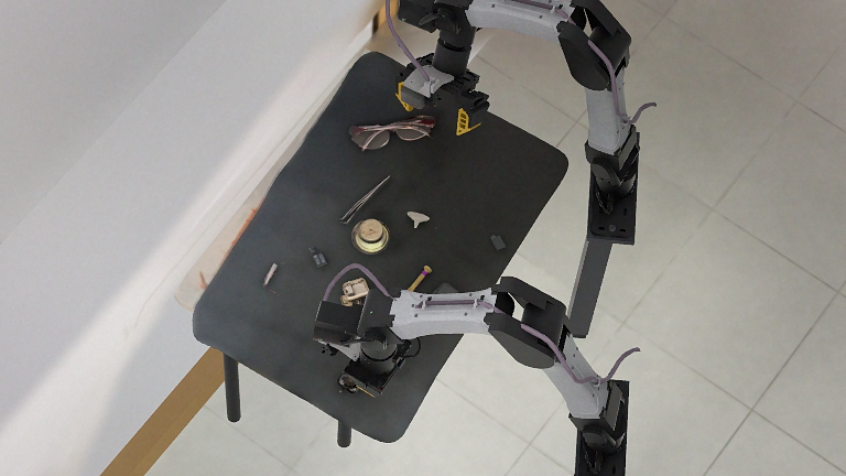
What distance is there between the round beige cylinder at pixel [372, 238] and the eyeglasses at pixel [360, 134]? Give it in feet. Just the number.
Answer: 0.7
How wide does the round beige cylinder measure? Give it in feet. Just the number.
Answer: 0.2
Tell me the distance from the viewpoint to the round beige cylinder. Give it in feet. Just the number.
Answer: 12.9
